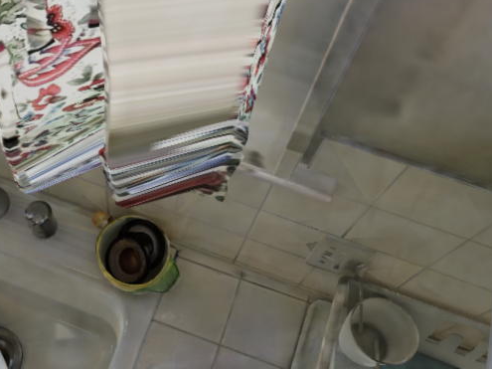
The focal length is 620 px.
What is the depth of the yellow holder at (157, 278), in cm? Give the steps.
Real size ≈ 12.3 cm
Edge pixels: (131, 214), (141, 294)
Size in pixels = √((141 - 131)² + (294 - 214)²) = 81 px
Distance = focal length · real size / size in pixels = 620 · 12.3 / 81 = 94.1 cm
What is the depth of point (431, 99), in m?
0.517
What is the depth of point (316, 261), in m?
0.858
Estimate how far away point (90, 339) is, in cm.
113.9
